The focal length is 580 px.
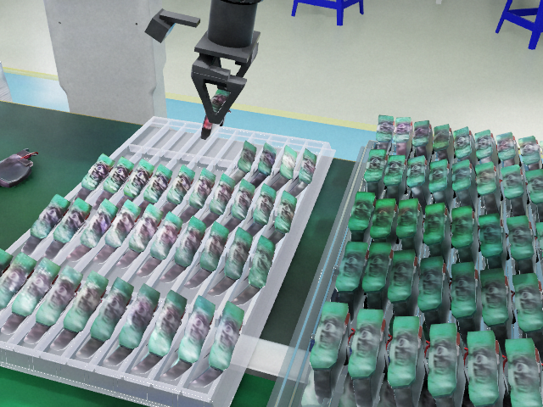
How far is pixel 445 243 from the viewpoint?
0.590 meters

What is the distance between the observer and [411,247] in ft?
1.927

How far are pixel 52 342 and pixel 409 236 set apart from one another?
36.5 cm

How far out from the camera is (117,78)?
3.596 ft

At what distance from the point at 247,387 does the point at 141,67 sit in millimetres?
716

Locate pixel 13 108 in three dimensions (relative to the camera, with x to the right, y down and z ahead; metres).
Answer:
(-0.465, -0.171, 1.051)

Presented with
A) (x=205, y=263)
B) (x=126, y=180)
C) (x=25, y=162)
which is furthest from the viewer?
(x=25, y=162)

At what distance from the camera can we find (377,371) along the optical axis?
0.452 m

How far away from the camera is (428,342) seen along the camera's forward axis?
0.489 m

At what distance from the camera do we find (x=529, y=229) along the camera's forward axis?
595 millimetres

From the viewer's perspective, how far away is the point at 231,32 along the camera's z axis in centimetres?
70.7

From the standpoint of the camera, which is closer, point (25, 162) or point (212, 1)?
point (212, 1)

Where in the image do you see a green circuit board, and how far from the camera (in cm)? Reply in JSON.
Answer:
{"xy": [187, 174], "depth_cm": 77.7}

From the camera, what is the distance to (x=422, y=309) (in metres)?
0.500

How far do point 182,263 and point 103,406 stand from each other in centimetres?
16.6

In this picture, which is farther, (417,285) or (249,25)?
(249,25)

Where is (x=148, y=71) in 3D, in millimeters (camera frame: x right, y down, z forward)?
(-229, -247, 1090)

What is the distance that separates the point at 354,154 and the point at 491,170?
1.736m
